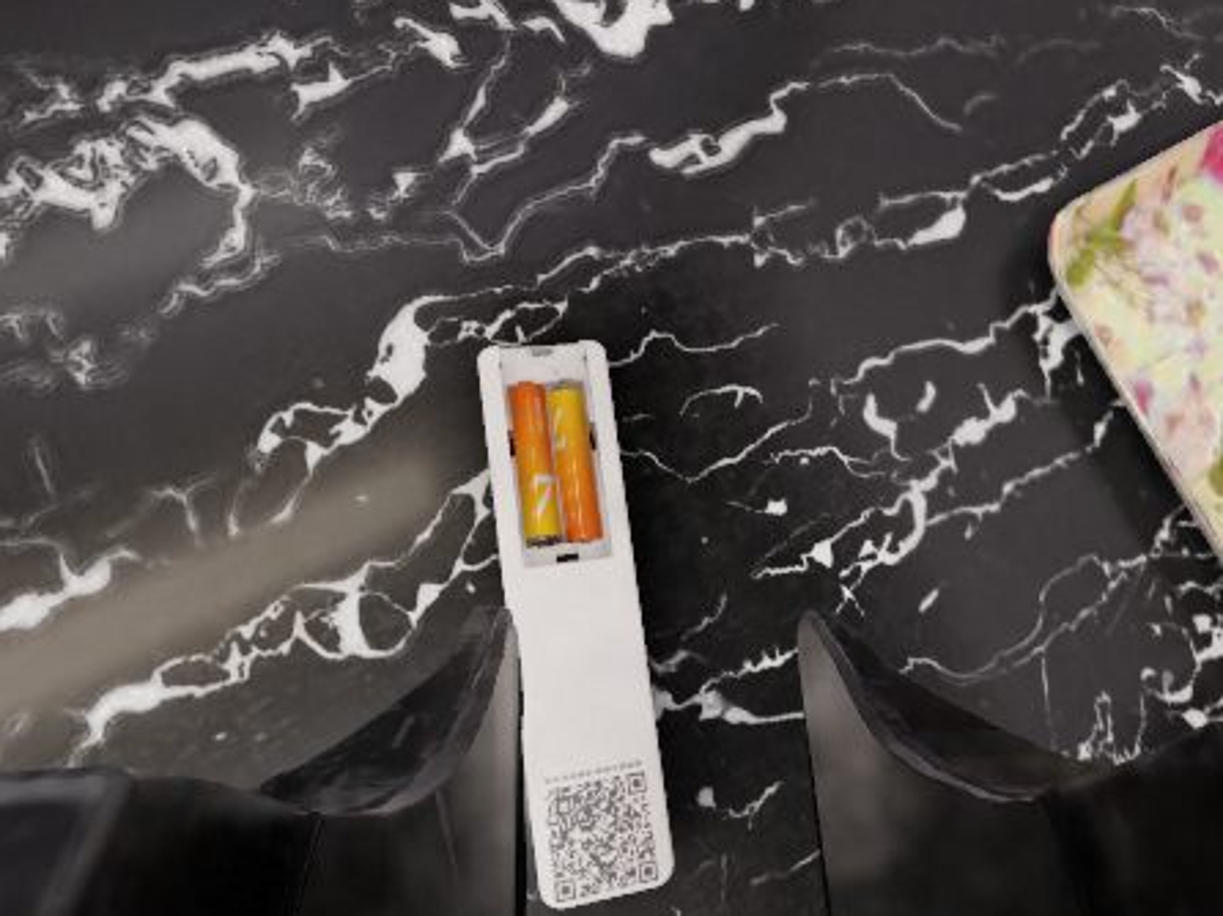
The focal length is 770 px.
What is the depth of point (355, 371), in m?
0.224
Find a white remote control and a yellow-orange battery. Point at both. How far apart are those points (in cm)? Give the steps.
White remote control: at (585, 695), depth ~ 20.5 cm
Yellow-orange battery: at (574, 492), depth ~ 21.4 cm
Offset in the image plane ~ 5.4 cm
Depth offset = 21.4 - 20.5 = 0.9 cm
Total distance = sqrt(offset in the image plane**2 + depth offset**2) = sqrt(5.4**2 + 0.9**2) = 5.5 cm
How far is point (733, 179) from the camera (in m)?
0.262
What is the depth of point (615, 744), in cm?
20.4
